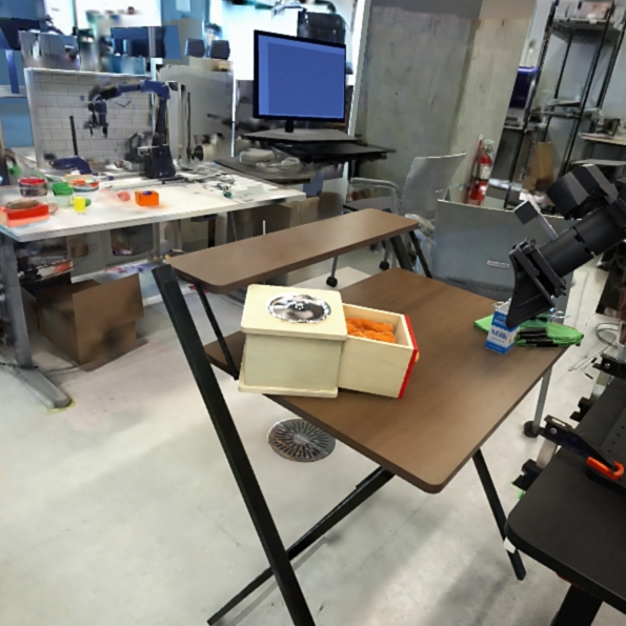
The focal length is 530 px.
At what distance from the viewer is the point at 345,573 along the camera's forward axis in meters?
1.325

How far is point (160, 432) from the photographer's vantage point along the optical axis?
173.3cm

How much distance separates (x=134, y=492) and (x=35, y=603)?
366 mm

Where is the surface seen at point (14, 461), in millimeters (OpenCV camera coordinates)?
(-889, 442, 1554)

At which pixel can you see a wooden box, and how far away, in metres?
(331, 358), 0.758 metres

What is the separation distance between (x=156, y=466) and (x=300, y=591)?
2.790ft

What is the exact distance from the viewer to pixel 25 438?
1.647 m

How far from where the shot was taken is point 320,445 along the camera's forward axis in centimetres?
175.5

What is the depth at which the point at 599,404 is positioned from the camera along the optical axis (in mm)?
830

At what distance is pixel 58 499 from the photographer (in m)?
1.445

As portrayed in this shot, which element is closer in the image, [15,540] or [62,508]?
[15,540]

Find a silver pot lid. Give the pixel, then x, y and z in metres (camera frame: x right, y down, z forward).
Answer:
(320, 310), at (0.011, -0.003, 0.789)

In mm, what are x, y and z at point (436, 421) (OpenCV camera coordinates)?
(177, 156, 756)

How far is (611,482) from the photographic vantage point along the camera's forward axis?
0.648 metres

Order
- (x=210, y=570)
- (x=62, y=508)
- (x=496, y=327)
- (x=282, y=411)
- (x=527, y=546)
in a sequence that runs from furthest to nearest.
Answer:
(x=282, y=411), (x=62, y=508), (x=210, y=570), (x=496, y=327), (x=527, y=546)

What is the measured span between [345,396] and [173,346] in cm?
157.8

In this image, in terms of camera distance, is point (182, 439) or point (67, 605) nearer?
point (67, 605)

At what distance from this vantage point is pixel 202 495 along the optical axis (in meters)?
1.511

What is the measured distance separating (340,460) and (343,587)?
458mm
